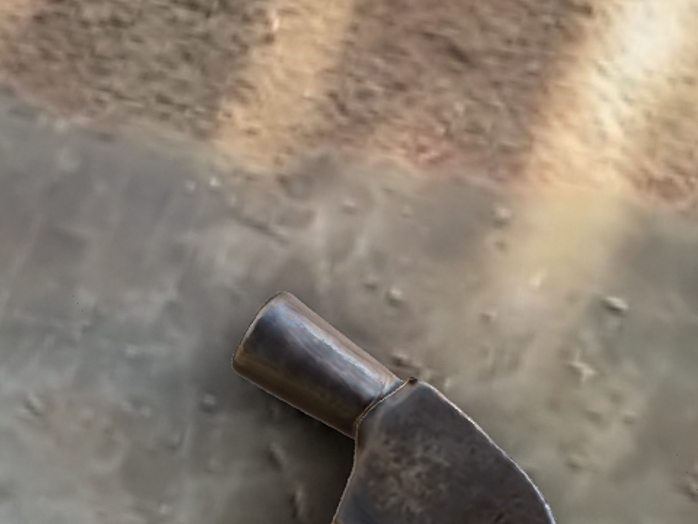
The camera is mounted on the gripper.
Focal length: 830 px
[request] How far is point [432, 393] from where the picture was taken in millimetres?
[reply] The picture puts point [432, 393] at a depth of 214 mm.
[request] How far is point [496, 513] from where the picture was taken in millimetres?
[reply] The picture puts point [496, 513] at a depth of 206 mm.
[request] How far is point [442, 421] from where the picture was taken in millimetres?
[reply] The picture puts point [442, 421] at a depth of 213 mm.
[request] How far is point [330, 399] from where the picture was taken in millimetres?
[reply] The picture puts point [330, 399] at a depth of 218 mm.
[request] How far is point [291, 361] from where the picture was taken in millimetres?
[reply] The picture puts point [291, 361] at a depth of 219 mm.
[request] How far is point [436, 479] from where the picture was taken in millimetres?
[reply] The picture puts point [436, 479] at a depth of 210 mm.
[request] depth of point [487, 523]
Report lengths in millimetres.
[reply] The camera depth at point [487, 523] is 206 mm.
[request] How far would I have to move to get from point [291, 361] to point [330, 399] in a straight line in millimetres?
[reply] The Euclidean distance from point [291, 361] to point [330, 399] measures 14 mm.
